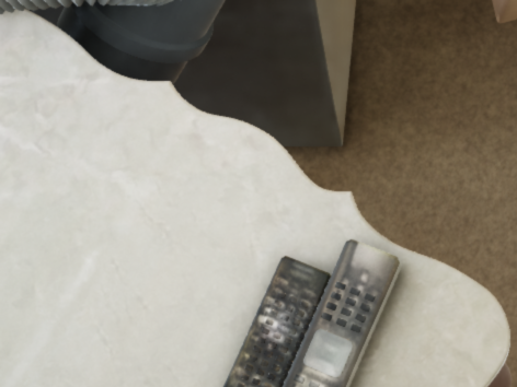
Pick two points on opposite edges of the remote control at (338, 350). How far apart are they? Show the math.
Real span ≈ 4.9 cm
Edges: (304, 336), (360, 360)
Apparent span = √((360 − 304)² + (360 − 336)²) = 61 px
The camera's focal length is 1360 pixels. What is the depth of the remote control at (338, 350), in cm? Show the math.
Distance = focal length × real span / apparent span = 1360 × 4.9 / 61 = 109.2 cm
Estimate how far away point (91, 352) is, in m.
1.133
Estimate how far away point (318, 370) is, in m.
1.083
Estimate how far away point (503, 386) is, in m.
1.355
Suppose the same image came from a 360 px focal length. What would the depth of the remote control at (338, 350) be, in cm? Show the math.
Distance = focal length × real span / apparent span = 360 × 4.9 / 61 = 28.9 cm
